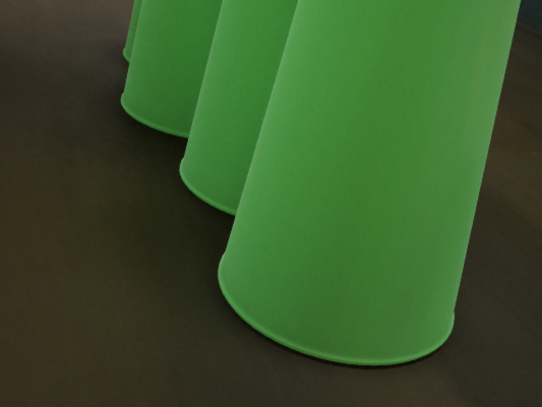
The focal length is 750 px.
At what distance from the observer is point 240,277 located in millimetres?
170

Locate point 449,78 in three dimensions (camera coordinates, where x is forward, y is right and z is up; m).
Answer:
(0.140, 0.034, 0.023)

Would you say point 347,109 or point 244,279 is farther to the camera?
point 244,279

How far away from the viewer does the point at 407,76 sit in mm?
139

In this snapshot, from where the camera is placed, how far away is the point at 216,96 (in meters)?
0.210

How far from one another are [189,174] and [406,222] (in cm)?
9.0

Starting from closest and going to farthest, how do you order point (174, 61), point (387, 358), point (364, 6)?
1. point (364, 6)
2. point (387, 358)
3. point (174, 61)

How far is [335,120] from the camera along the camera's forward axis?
14.6cm

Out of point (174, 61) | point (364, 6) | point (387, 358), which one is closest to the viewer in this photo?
point (364, 6)

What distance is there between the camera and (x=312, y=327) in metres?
0.159

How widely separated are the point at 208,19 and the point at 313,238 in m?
0.116

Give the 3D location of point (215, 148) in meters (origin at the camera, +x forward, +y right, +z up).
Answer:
(0.212, -0.016, 0.016)

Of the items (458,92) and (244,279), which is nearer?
(458,92)

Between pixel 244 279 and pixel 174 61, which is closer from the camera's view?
pixel 244 279

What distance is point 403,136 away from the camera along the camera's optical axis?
14.3 cm

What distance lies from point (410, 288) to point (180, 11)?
0.436 feet

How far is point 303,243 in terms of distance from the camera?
0.155 m

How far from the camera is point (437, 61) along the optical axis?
13.8 centimetres

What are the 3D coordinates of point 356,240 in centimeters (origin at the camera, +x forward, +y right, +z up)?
(15.1, 1.7, -0.8)

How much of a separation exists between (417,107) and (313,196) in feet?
0.090

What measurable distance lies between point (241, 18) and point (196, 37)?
5.0 centimetres

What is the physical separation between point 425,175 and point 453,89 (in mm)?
18

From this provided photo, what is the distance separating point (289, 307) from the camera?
0.160m
